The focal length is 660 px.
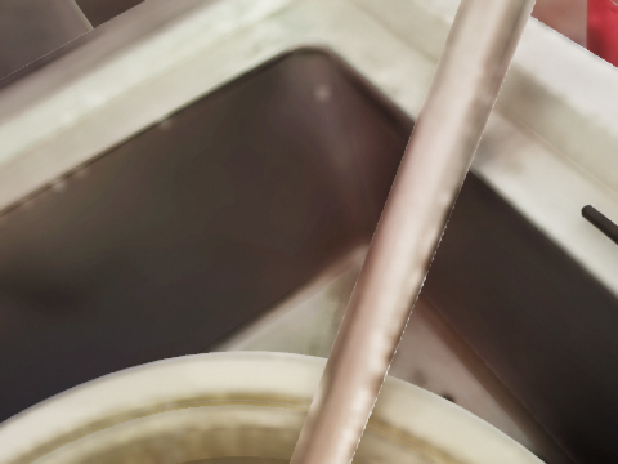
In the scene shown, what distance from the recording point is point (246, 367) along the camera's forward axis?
10.70 inches

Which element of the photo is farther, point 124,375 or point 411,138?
point 124,375

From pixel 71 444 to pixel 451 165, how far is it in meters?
0.195

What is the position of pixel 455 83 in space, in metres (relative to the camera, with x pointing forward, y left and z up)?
(0.239, -0.053, 0.054)

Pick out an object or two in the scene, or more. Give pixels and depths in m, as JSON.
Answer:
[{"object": "long utensil handle", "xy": [489, 47], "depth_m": 0.235}]

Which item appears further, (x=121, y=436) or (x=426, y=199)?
(x=121, y=436)

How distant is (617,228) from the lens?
21.6 cm

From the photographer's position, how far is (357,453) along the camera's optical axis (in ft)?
0.833

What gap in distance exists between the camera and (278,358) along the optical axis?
0.888 feet

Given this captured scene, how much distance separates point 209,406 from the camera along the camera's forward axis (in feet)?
0.907

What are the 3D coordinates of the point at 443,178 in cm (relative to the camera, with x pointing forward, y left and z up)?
(23.6, -4.9, 1.9)

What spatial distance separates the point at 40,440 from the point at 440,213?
0.613 feet

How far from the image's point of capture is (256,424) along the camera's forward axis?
27.0 centimetres

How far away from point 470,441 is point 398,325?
0.158ft

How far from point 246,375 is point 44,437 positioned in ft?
0.287

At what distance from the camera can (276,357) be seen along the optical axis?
0.890 feet

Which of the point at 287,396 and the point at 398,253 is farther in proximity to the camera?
the point at 287,396

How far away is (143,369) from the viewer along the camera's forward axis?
284mm
